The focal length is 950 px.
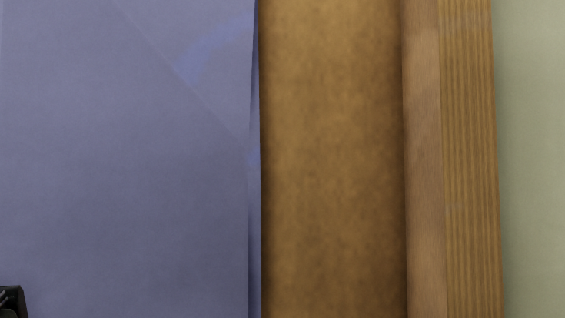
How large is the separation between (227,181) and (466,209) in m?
0.034

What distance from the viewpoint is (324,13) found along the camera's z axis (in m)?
0.149

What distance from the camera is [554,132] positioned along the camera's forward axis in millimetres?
161

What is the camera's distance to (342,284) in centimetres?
14.1

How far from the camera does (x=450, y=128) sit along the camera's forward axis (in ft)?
0.428

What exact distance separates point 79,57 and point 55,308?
0.113 ft

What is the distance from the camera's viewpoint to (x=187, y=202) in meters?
0.134

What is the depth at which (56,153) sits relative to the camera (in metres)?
0.127

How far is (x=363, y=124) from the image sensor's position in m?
0.146

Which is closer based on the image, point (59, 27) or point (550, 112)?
point (59, 27)

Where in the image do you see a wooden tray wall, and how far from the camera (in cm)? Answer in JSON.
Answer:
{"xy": [435, 269], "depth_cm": 13.0}

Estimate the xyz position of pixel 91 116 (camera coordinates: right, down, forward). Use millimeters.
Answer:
(-26, -6, 130)

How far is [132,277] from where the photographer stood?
5.04 inches

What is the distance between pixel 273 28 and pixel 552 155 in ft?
0.172

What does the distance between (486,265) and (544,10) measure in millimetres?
57

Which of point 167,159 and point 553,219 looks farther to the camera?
point 553,219

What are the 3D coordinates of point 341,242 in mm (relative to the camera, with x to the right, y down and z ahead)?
(9, 12, 142)
